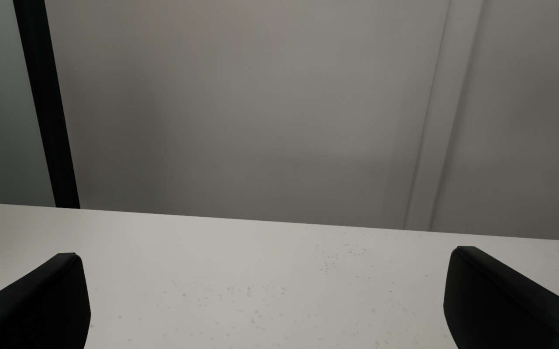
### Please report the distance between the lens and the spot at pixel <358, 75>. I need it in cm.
101.2 cm.

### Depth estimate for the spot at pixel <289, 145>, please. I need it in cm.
109.2 cm.

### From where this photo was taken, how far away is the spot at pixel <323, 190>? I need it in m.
1.144 m.

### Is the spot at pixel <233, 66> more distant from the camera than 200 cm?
No.

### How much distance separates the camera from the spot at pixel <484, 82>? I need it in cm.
101.1 cm.

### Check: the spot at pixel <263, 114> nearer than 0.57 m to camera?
No.

